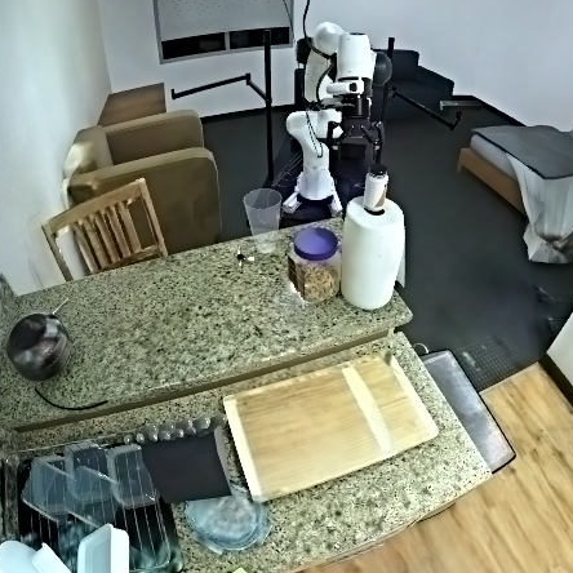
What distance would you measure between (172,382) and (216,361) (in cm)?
12.1

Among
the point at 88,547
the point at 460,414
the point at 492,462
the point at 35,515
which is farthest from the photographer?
the point at 460,414

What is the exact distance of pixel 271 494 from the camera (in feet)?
2.587

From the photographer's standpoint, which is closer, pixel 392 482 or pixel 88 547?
pixel 88 547

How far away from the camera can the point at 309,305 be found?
1.073m

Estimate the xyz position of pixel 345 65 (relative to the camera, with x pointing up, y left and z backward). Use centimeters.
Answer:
(55.2, -13.8, -86.7)

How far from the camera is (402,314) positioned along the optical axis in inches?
40.74

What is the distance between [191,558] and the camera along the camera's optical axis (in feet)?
2.318

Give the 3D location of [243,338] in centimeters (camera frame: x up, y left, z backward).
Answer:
(-13.4, 11.1, -100.0)

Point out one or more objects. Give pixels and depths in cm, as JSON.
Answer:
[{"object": "cutting board", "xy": [320, 409], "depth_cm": 94.4}, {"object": "white paper towel roll", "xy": [367, 239], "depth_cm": 88.2}, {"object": "wooden seat", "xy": [130, 194], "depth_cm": 147.7}, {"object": "dark round appliance", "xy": [31, 336], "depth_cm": 85.9}, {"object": "knife block", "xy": [174, 471], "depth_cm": 73.7}]

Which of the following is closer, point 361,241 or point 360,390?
point 361,241

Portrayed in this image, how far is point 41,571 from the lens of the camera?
0.465 metres

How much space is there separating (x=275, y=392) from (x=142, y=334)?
0.388 m

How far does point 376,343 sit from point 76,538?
0.964 m

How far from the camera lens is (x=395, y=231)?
87.5 centimetres

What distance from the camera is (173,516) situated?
2.545 ft

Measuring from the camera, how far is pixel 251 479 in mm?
816

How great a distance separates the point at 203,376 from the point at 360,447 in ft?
1.347
